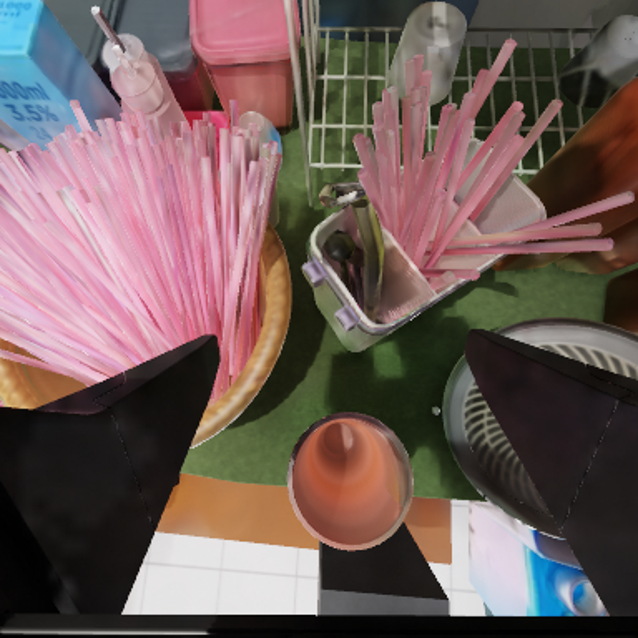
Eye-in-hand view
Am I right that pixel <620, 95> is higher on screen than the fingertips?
Yes.
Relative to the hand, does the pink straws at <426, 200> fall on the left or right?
Easy: right.
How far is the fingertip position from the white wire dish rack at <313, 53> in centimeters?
Looks like 42.4 cm.
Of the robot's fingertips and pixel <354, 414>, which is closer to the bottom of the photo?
Pixel <354, 414> is closer to the bottom edge than the robot's fingertips.
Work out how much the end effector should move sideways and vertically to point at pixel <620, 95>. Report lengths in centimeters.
Translate 20.9 cm to the right and 10.6 cm up.
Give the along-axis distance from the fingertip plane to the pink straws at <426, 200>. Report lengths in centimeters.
16.4 cm in the pointing direction.
